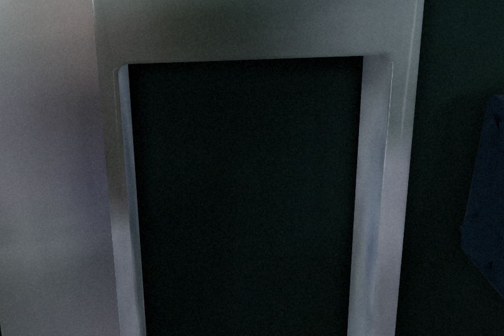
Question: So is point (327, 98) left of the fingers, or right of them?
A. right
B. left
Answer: A. right

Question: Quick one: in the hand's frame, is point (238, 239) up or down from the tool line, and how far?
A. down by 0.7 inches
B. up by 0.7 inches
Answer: A. down by 0.7 inches

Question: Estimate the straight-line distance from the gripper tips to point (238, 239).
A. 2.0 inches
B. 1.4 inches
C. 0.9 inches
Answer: C. 0.9 inches

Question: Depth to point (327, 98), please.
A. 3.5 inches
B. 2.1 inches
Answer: A. 3.5 inches

